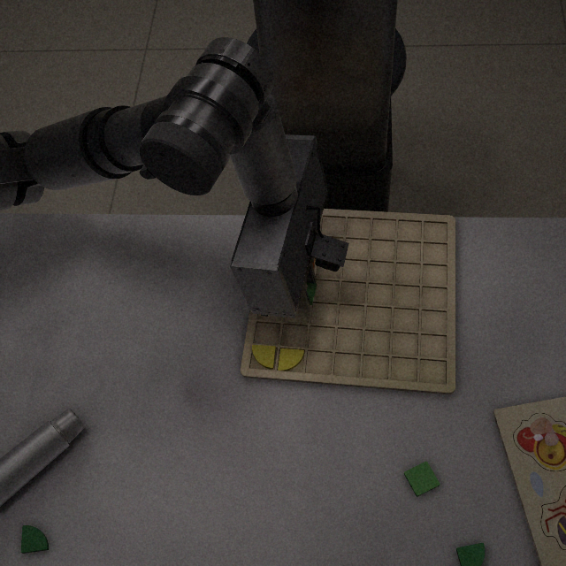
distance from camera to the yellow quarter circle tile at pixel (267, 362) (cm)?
The yellow quarter circle tile at pixel (267, 362) sits about 76.7 centimetres away.

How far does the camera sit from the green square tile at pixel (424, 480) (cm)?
It's 69.6 centimetres away.

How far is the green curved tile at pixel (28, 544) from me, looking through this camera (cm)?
69.2 centimetres from the camera.

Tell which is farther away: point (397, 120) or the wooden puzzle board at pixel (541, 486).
Point (397, 120) sits farther back.

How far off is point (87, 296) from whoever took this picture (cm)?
Roughly 83.4 centimetres.

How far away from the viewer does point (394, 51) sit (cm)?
The camera is 139.1 centimetres from point (394, 51).

